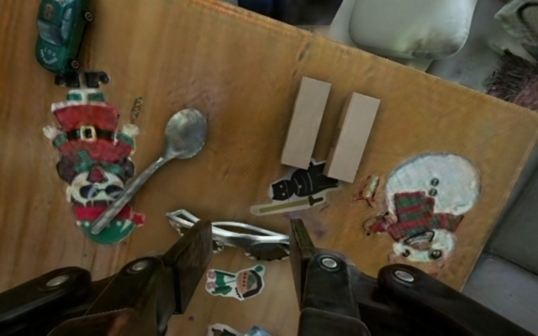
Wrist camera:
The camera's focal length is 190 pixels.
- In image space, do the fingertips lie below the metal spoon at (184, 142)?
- Yes.
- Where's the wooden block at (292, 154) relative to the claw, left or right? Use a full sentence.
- Measured against the claw, the wooden block at (292, 154) lies right.
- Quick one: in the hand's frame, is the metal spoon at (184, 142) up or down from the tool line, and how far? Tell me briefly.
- You'd move 0.053 m up.
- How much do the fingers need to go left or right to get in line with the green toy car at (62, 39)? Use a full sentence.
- The side offset from the fingertips to the green toy car at (62, 39) works out to 0.155 m left.
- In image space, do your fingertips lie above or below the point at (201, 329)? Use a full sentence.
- In the image, the fingertips are above the point at (201, 329).
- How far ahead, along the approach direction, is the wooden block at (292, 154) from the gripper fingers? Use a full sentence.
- Along where the gripper points, the separation between its tips and the wooden block at (292, 154) is 0.065 m.
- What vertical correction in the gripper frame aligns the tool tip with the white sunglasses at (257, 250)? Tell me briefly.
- The gripper should go 0.045 m down.
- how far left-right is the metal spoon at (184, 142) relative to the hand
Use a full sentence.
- In the left-right direction, the metal spoon is displaced from the claw by 0.069 m left.
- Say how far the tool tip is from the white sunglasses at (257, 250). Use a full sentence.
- The gap from the gripper tips to the white sunglasses at (257, 250) is around 0.075 m.
